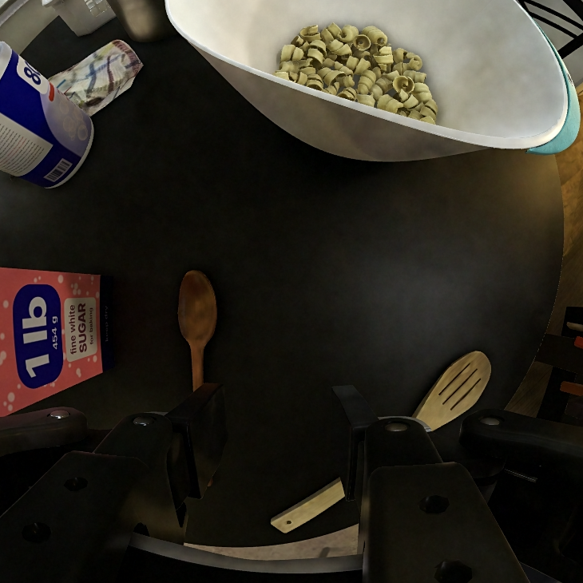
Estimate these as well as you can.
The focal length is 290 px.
<question>In this picture, how far from the camera is the brown wooden spoon near 192,296, in inches? Format: JSON</question>
<answer>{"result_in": 10.0}</answer>
<question>Would you say the spot at pixel 470,156 lies more than 5 inches from where the camera is? Format: JSON</question>
<answer>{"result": true}</answer>
<question>What's the depth of the slotted wooden utensil near 469,370 in this frame, in inches? Format: JSON</question>
<answer>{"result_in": 10.0}</answer>
<question>Between the spot at pixel 245,406 and the spot at pixel 286,106, which is further from where the shot was taken? Format: JSON</question>
<answer>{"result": "spot at pixel 245,406"}</answer>
<question>What distance separates the spot at pixel 307,235 from the camera, in inches? Format: JSON</question>
<answer>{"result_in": 10.2}</answer>
<question>How far away from the viewer does the spot at pixel 378,176 sit, in inches? Format: JSON</question>
<answer>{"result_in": 10.3}</answer>
<question>Say the depth of the spot at pixel 480,344. (in inches) Format: JSON</question>
<answer>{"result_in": 10.3}</answer>
